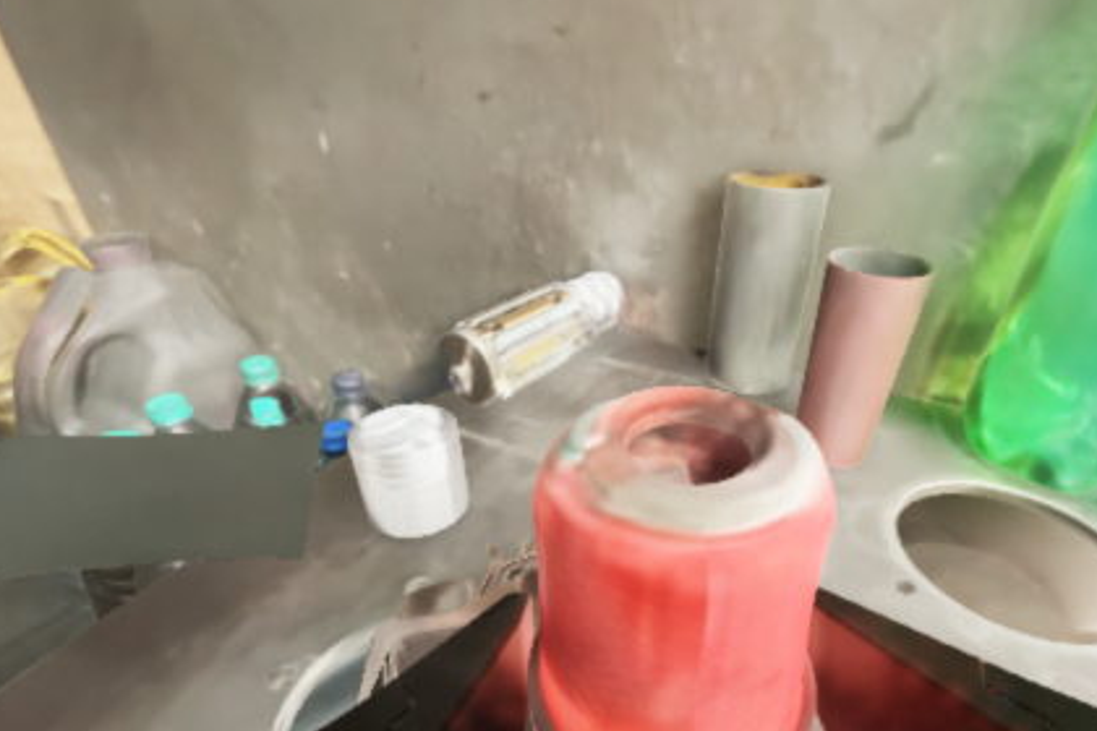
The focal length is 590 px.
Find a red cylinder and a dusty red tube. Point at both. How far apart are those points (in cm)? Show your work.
Red cylinder: pixel (690, 635), depth ~ 6.1 cm
Dusty red tube: pixel (865, 358), depth ~ 26.3 cm
Difference in the image plane ~ 12.1 cm
Depth difference = 26.3 - 6.1 = 20.2 cm
Distance = sqrt(difference in the image plane**2 + depth difference**2) = sqrt(12.1**2 + 20.2**2) = 23.5 cm
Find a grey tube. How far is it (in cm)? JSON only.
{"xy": [758, 225], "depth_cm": 30.5}
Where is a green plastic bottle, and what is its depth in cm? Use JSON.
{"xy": [1080, 351], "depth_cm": 25.1}
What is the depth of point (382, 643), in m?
0.13
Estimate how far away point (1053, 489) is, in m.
0.29
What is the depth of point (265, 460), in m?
0.15
